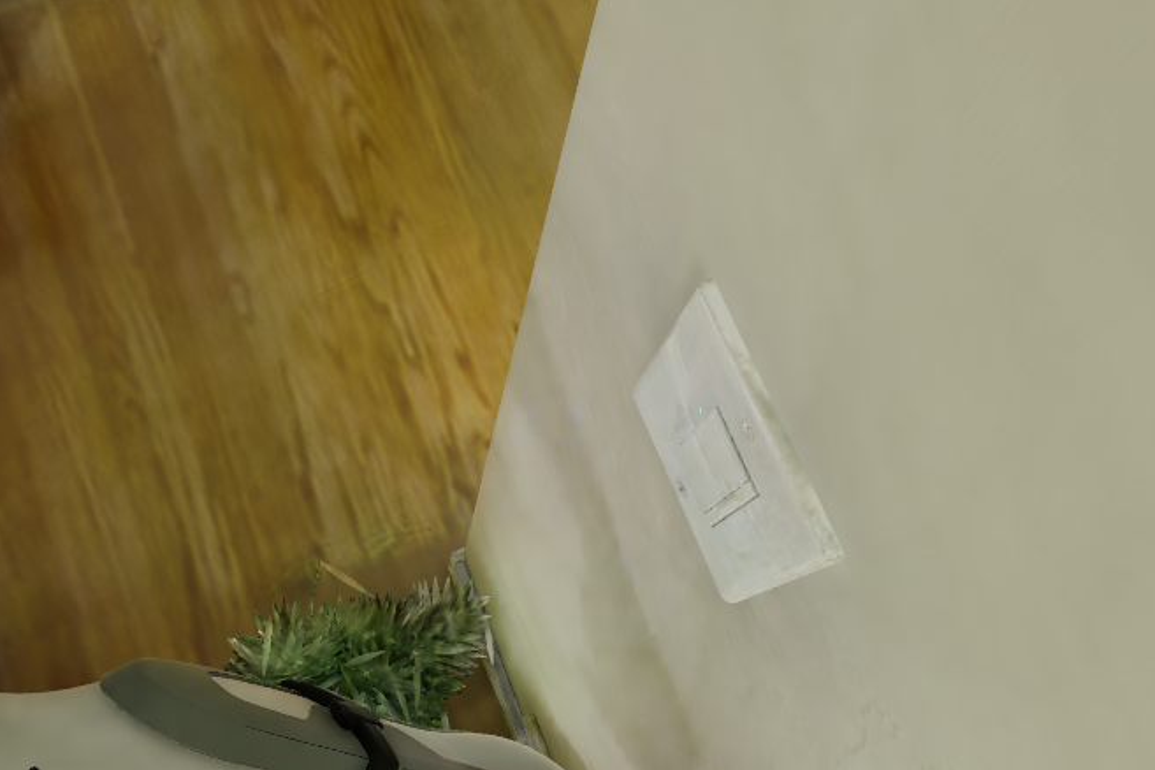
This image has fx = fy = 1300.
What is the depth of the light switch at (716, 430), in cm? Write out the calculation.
Real size ≈ 7.9 cm
Edge pixels: (671, 330), (785, 581)
Size in pixels = sqrt((785 - 671)^2 + (581 - 330)^2) = 276 px
Depth = focal length * real size / size in pixels = 1300 * 7.9 / 276 = 37.2 cm
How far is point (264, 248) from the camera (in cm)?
180.6
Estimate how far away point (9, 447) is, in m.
1.682
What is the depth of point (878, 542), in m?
0.309
